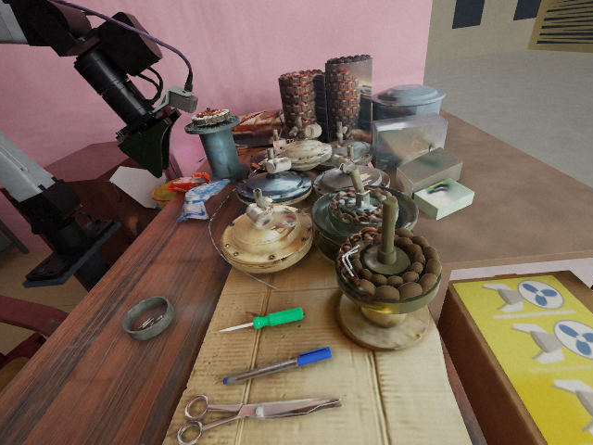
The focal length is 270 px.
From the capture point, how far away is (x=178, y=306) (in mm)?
472

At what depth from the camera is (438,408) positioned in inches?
11.28

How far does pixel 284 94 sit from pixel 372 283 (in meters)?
0.72

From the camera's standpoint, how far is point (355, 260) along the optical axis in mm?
336

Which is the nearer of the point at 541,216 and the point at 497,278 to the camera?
the point at 541,216

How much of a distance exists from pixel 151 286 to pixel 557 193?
2.925ft

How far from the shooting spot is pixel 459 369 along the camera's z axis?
22.39 inches

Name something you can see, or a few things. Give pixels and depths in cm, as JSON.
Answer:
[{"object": "silver scissors", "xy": [288, 408], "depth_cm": 30.6}, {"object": "wound stator", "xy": [384, 256], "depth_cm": 32.5}]

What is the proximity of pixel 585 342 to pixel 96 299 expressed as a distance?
886mm

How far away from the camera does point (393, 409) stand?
29.3 centimetres

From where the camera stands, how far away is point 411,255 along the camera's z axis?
346 mm

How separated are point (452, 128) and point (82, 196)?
5.162 ft

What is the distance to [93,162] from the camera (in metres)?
1.36

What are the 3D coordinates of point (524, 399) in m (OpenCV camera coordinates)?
(0.356, 0.274, 0.398)

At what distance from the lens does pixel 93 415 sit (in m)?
0.34

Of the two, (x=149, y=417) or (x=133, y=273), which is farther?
(x=133, y=273)

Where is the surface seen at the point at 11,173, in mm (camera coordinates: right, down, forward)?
(-521, -90, 518)

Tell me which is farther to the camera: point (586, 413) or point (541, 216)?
point (541, 216)
